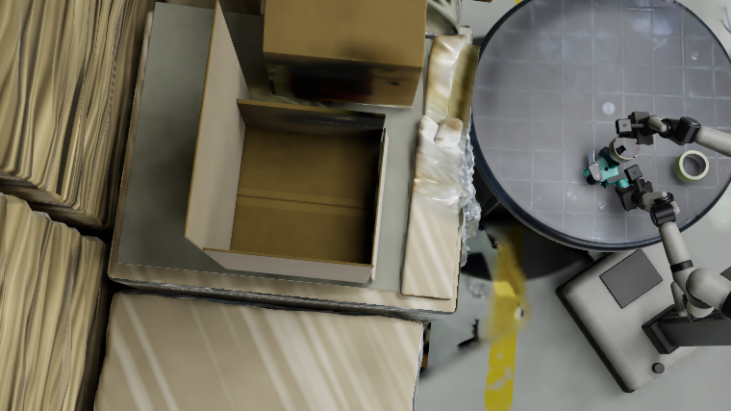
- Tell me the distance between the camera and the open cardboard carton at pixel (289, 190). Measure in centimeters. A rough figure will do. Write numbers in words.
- two hundred forty-nine centimetres
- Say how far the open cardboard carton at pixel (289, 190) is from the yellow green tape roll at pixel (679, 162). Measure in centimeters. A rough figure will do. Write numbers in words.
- one hundred twenty-seven centimetres
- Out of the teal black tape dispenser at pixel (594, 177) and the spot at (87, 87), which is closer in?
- the spot at (87, 87)
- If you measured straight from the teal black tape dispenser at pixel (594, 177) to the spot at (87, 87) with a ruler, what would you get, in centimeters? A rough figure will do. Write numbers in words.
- one hundred fifty-six centimetres
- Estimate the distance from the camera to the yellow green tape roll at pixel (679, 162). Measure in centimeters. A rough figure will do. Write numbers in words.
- two hundred seventy-six centimetres
